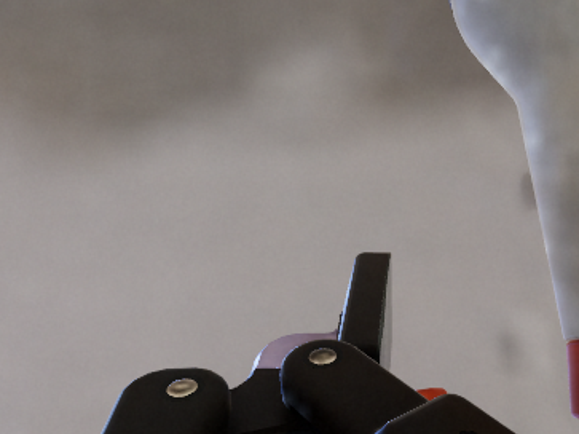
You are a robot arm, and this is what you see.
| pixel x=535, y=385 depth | 36.9 centimetres. |
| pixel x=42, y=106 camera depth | 40.1 centimetres. |
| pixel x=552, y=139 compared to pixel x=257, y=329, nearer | Pixel x=552, y=139. |
